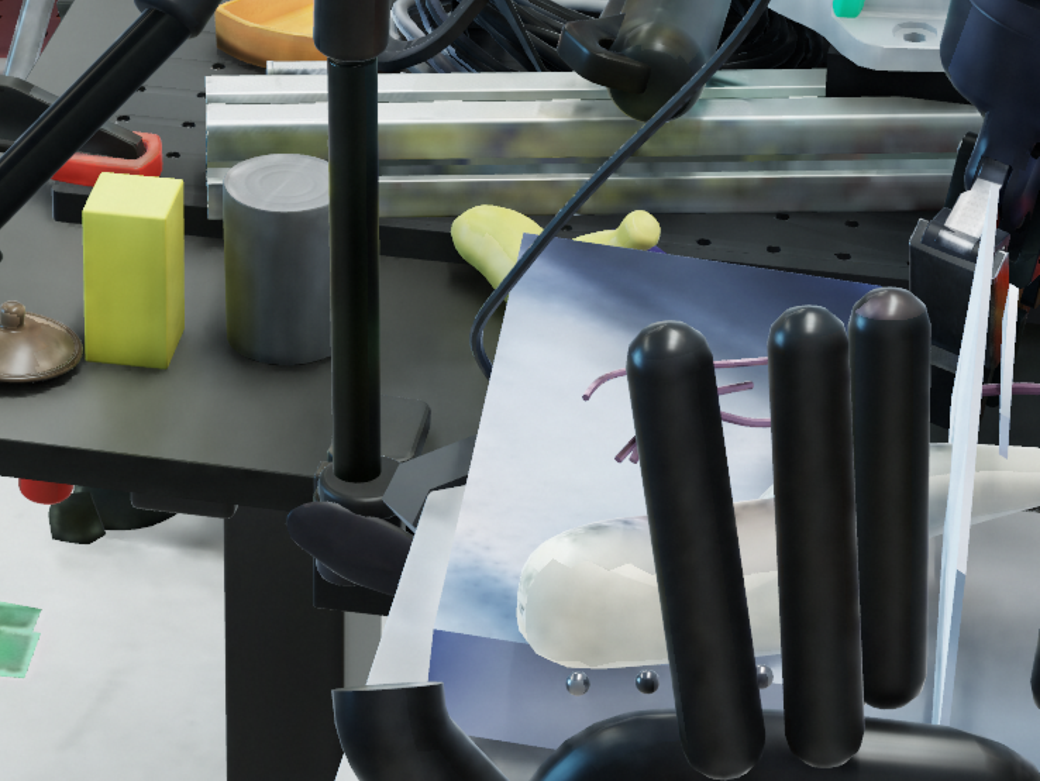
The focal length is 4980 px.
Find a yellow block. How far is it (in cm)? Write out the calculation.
Pixel: (143, 312)
Edge pixels: (133, 174), (133, 366)
Span in pixels = 366 - 174 = 192 px
True span ≈ 6.7 cm
Depth = focal length * true span / span in pixels = 4980 * 6.7 / 192 = 173.8 cm
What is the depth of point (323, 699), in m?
2.056
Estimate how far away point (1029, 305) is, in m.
1.675
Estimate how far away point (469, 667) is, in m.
1.325
